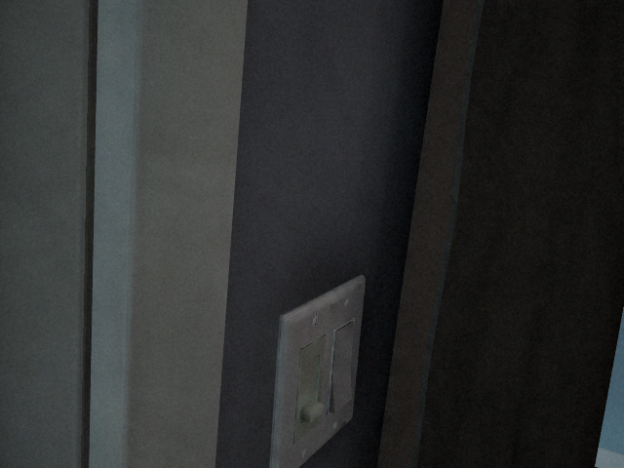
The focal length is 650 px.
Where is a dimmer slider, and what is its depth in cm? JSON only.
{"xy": [311, 412], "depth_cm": 43.0}
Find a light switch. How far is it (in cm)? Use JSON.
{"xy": [345, 337], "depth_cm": 47.3}
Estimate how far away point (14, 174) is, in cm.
25.2
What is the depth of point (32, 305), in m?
0.259
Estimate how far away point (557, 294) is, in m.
0.539
